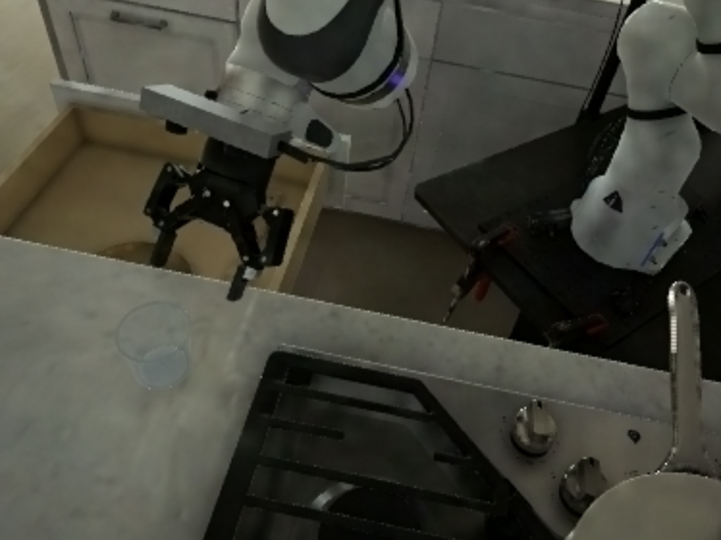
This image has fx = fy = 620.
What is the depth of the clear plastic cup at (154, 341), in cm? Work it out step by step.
Actual span ≈ 8.6 cm
Edge pixels: (154, 300), (154, 389)
Span in the image = 389 − 300 = 89 px
Distance from the camera = focal length × actual span / span in the image = 620 × 8.6 / 89 = 59.9 cm
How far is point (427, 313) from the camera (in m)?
1.89
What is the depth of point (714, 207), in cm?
122.0
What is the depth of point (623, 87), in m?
1.55
